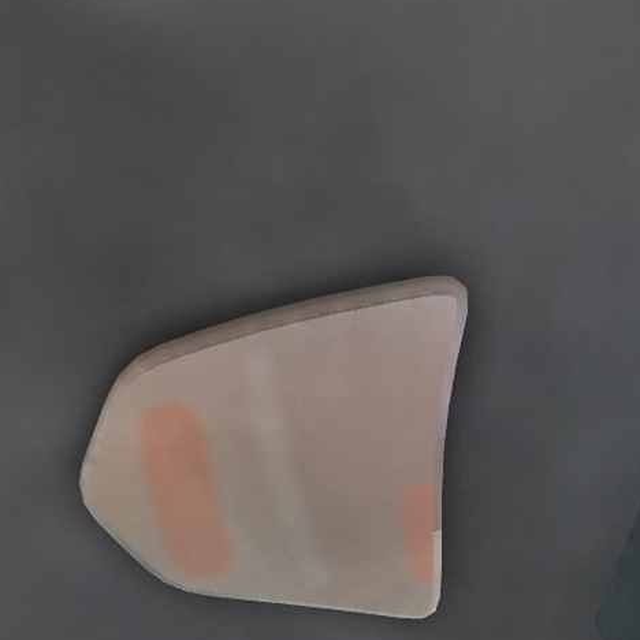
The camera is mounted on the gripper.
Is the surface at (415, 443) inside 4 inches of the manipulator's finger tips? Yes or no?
Yes.

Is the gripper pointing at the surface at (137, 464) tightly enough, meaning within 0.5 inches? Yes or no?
No.

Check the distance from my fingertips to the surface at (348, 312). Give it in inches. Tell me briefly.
Something like 1.5 inches.

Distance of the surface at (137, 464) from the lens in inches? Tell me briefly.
Maybe 5.8 inches.

